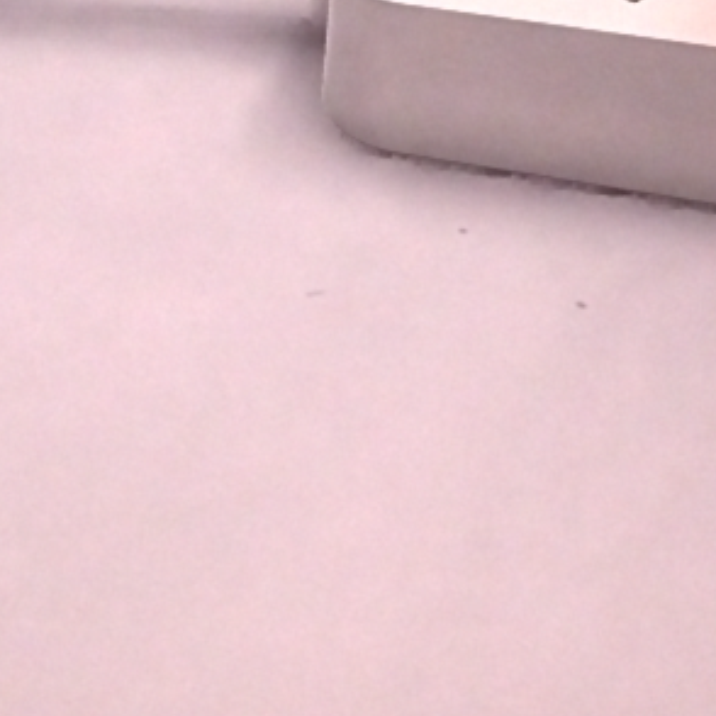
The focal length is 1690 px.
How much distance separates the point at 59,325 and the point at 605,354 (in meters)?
0.08

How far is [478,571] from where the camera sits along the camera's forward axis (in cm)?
22.5

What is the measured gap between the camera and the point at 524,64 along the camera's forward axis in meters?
0.27

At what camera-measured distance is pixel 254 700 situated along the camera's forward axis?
210mm

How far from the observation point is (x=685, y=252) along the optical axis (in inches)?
10.81

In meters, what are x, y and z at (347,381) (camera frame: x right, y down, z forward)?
(-0.002, 0.003, 0.251)

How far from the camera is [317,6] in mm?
330

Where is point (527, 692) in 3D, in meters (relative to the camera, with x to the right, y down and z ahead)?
(0.021, 0.041, 0.211)

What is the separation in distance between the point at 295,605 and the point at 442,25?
0.10m

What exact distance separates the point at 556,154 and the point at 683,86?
0.081ft

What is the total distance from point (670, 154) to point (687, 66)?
0.64 inches

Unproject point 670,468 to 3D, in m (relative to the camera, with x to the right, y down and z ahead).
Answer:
(0.043, 0.015, 0.239)

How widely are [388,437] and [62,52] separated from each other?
118 mm

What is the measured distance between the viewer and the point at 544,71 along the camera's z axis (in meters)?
0.27

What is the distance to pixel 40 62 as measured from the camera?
0.31 meters

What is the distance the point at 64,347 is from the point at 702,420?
95mm

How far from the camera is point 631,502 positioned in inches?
9.23

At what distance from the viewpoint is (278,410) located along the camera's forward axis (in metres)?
0.25
